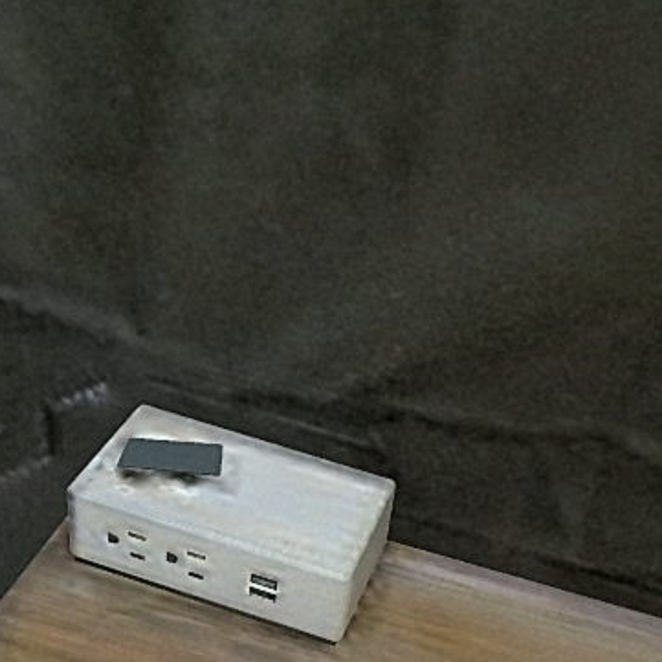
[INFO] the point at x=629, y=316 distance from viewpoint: 481 millimeters
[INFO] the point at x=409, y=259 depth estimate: 509 millimeters
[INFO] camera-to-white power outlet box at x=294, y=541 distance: 494 millimeters
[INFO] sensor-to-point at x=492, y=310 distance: 507 millimeters
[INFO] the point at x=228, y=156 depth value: 518 millimeters
